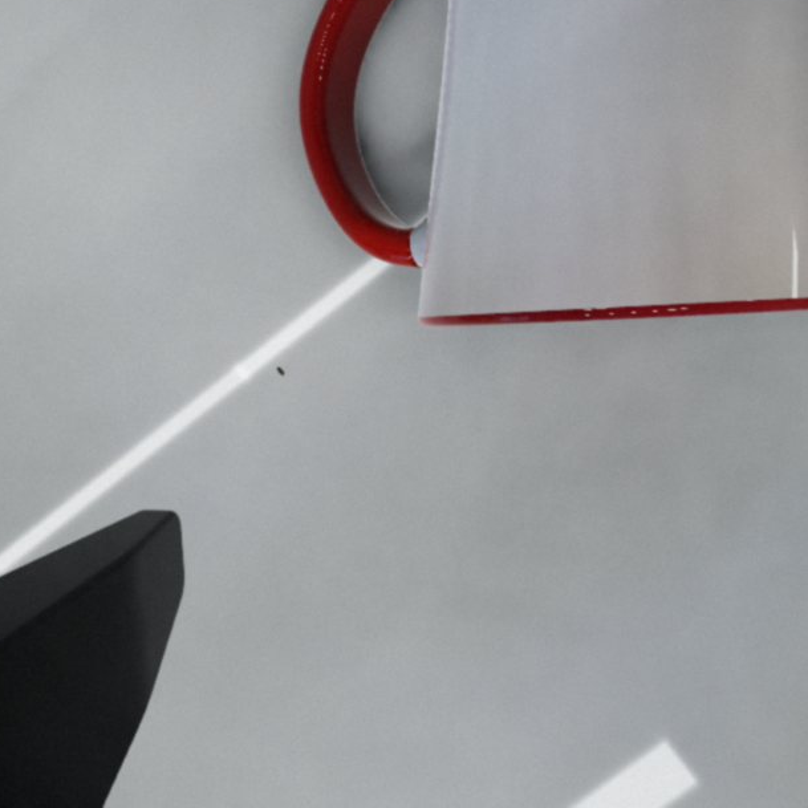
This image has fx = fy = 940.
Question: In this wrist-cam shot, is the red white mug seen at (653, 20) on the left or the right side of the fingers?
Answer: right

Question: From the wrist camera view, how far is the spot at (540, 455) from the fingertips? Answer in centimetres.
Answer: 13

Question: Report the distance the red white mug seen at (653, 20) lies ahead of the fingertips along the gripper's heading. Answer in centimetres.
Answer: 6

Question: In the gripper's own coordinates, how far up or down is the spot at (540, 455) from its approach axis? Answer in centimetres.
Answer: down: 4

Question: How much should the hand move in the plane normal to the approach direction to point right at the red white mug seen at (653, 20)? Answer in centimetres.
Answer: right: 2 / up: 6

